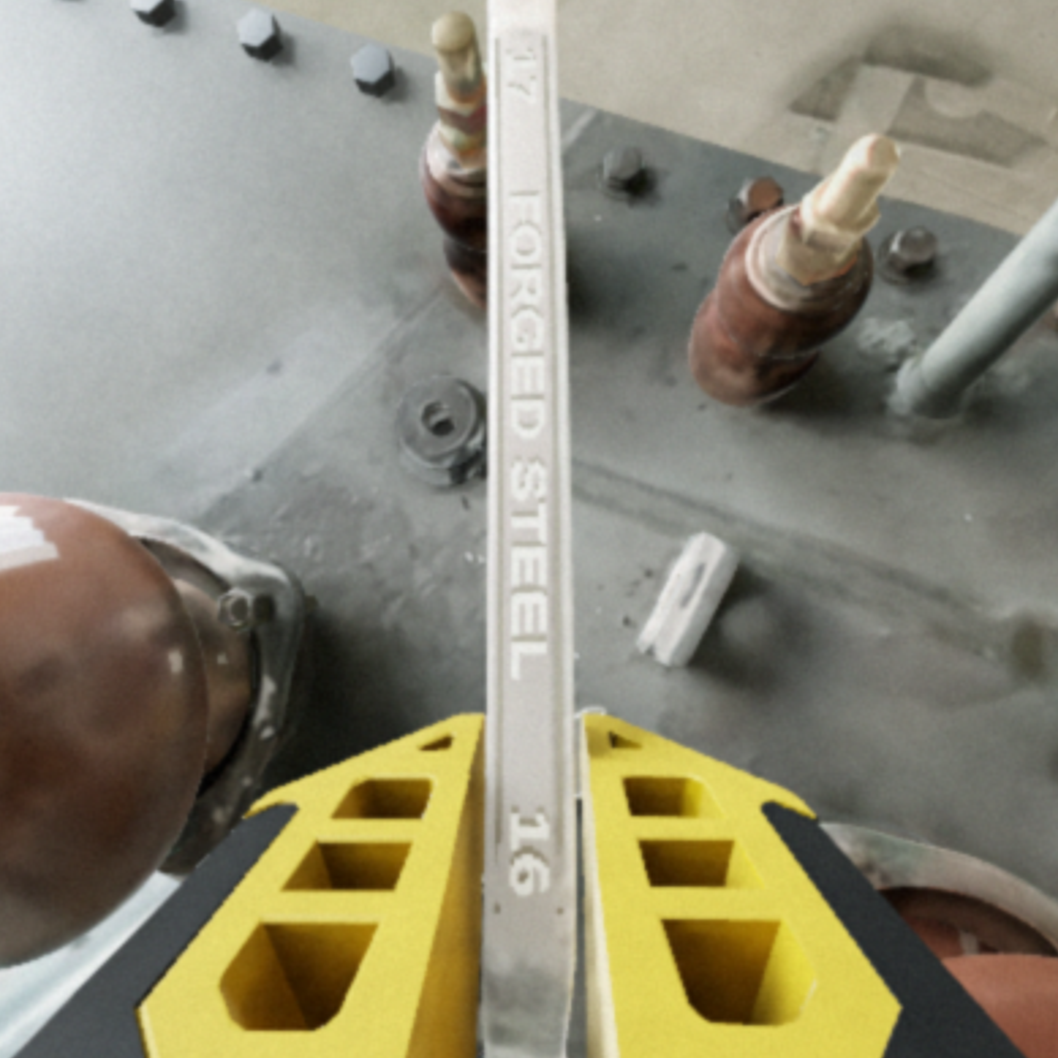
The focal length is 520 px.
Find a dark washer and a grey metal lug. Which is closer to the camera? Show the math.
Dark washer: at (463, 412), depth ≈ 23.4 cm
Grey metal lug: at (670, 640), depth ≈ 19.0 cm
Comparison: 19.0 < 23.4
Answer: grey metal lug
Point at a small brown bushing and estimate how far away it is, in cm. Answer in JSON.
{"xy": [825, 259], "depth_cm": 15.0}
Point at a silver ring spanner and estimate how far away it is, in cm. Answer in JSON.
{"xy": [545, 871], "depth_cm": 6.9}
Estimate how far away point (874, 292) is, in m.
0.22
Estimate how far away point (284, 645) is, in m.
0.20
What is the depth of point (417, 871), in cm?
5.1
